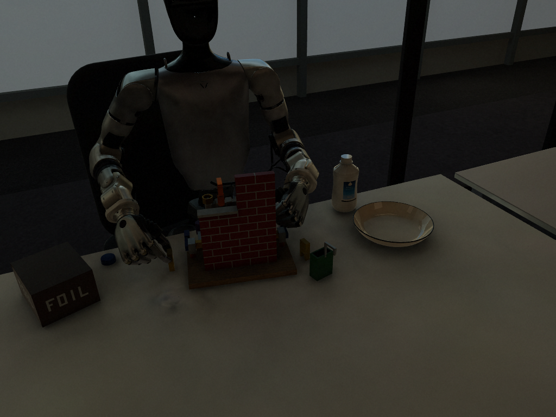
Measured point to point, the bottle at column 344, row 191 and the green rectangular container at column 317, row 267 are 28.4cm apart.
In this image, the depth of the bottle at column 344, row 191 is roughly 113.5cm.
The green rectangular container at column 317, row 267 is at a depth of 91.7cm.
